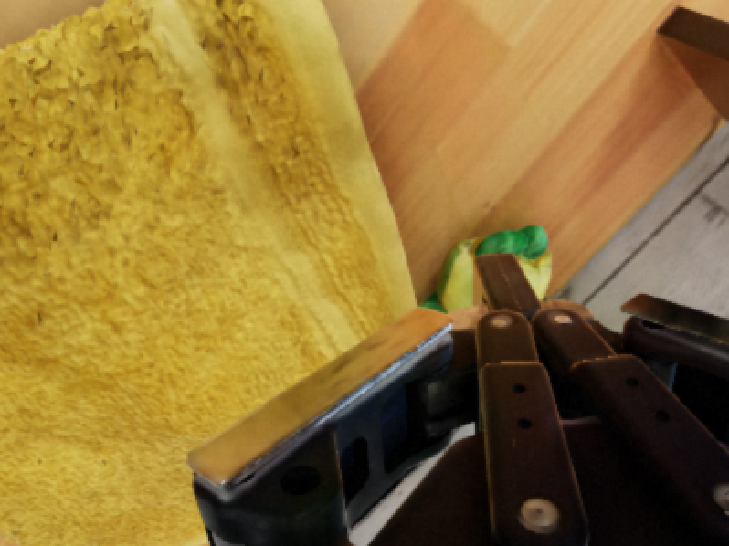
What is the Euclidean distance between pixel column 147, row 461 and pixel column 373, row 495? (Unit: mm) Close to 111 mm.
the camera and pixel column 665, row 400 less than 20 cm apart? yep
